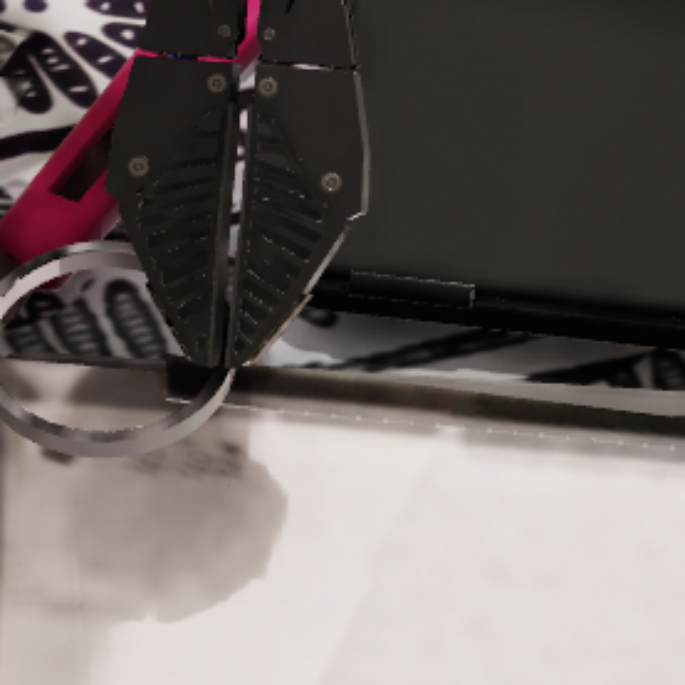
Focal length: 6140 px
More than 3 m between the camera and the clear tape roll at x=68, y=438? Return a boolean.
false

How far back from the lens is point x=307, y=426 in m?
1.57

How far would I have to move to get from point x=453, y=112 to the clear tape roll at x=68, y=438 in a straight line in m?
0.19

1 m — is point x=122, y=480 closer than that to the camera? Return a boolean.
false

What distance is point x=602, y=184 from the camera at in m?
1.61

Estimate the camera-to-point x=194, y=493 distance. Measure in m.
1.55

